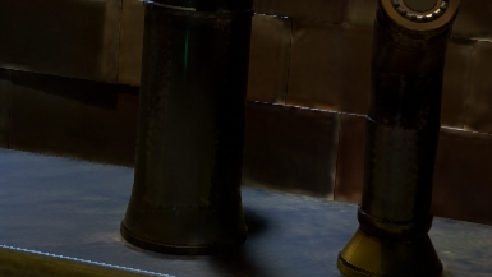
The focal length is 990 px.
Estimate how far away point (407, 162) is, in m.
0.423
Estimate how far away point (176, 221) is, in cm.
44.0
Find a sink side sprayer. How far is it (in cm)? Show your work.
Position in the image: (405, 190)
Edge pixels: (368, 95), (440, 104)
Span in the image = sqrt((440 - 368)^2 + (104 - 95)^2) = 73 px
Actual span ≈ 3.1 cm
Depth = focal length * actual span / span in the image = 990 * 3.1 / 73 = 42.0 cm
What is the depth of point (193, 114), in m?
0.434
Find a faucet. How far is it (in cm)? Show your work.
Position in the image: (180, 111)
Edge pixels: (144, 21), (251, 29)
Span in the image = sqrt((251 - 144)^2 + (29 - 21)^2) = 107 px
Actual span ≈ 4.7 cm
Depth = focal length * actual span / span in the image = 990 * 4.7 / 107 = 43.5 cm
